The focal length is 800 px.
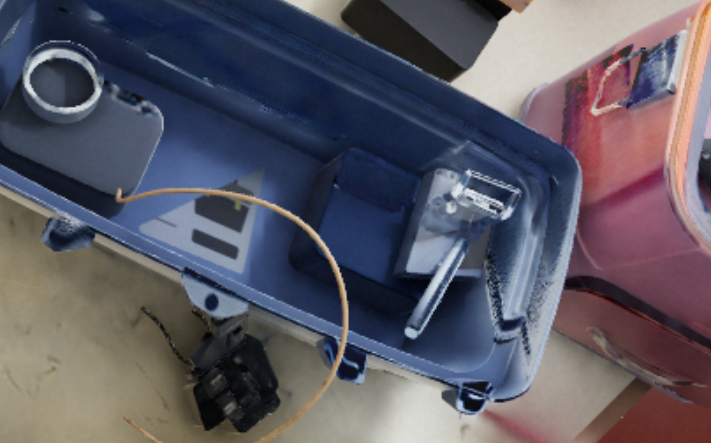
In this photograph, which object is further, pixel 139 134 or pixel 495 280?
pixel 495 280

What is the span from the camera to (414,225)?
1.838ft

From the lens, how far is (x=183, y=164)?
0.573 meters

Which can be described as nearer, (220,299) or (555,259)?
(220,299)

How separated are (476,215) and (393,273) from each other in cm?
7.2

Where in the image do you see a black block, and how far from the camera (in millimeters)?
(423,6), 634 millimeters

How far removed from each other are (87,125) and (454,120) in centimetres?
24.3

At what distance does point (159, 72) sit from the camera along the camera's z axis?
0.564 m

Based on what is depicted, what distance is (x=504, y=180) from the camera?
0.575 metres

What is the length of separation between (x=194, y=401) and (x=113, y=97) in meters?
0.204

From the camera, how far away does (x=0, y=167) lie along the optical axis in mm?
418

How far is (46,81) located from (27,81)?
0.024 meters

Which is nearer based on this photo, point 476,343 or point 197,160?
point 476,343

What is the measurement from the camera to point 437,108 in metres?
0.545

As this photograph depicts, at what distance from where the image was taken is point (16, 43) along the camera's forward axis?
0.495 metres

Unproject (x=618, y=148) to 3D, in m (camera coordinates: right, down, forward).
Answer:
(0.169, -0.049, 0.550)

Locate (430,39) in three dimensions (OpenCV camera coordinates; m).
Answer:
(0.057, -0.142, 0.629)

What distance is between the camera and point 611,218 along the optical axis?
0.534 meters
